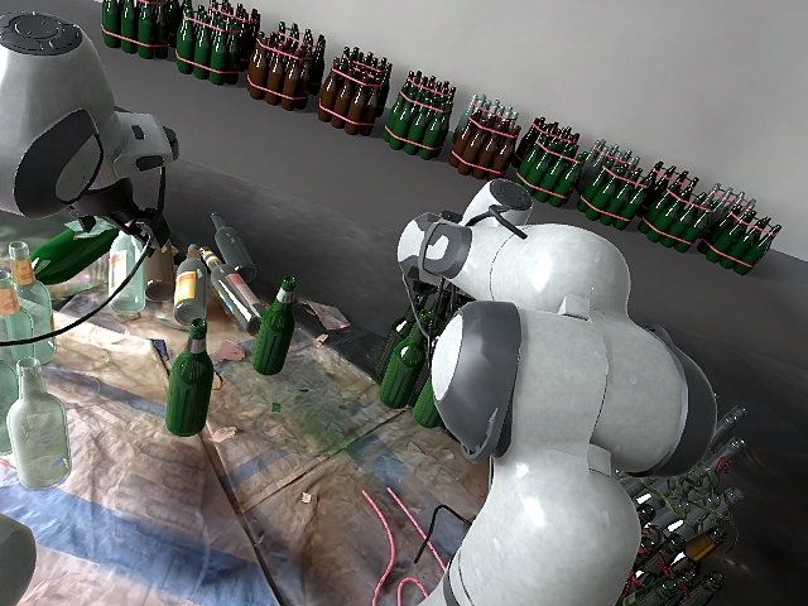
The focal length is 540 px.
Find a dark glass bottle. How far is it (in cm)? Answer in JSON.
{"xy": [227, 245], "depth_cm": 141.5}
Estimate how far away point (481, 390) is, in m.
0.363
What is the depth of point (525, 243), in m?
0.479
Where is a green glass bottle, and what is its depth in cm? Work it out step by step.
Pixel: (272, 342)
Edge pixels: (261, 320), (293, 330)
Size in pixels = sqrt((293 - 261)^2 + (330 - 320)^2) = 34 px
Real size: about 6.9 cm
Depth = focal length * real size / size in pixels = 540 * 6.9 / 34 = 109.6 cm
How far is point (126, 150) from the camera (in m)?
0.600
